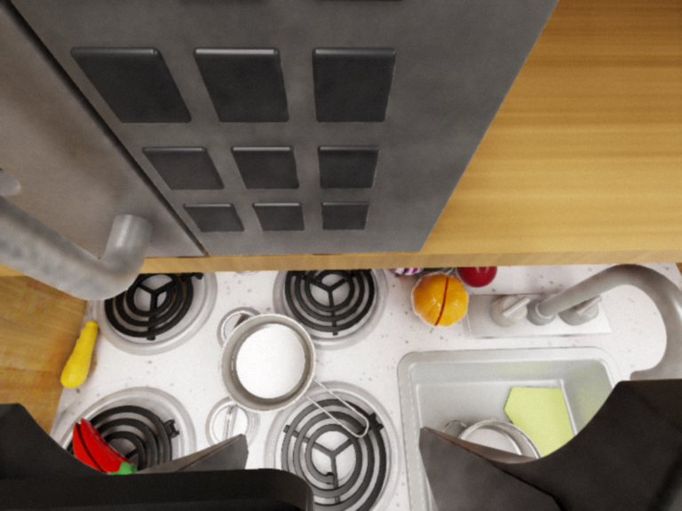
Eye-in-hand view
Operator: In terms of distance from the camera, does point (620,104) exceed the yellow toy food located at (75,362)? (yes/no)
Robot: no
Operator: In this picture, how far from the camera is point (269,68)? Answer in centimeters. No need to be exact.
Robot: 6 centimeters from the camera.
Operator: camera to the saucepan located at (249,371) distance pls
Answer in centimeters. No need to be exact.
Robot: About 37 centimeters.
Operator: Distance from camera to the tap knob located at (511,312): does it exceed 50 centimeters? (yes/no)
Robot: no
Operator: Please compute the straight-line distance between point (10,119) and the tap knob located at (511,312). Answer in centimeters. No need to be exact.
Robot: ~39 centimeters
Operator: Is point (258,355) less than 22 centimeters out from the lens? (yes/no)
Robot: no
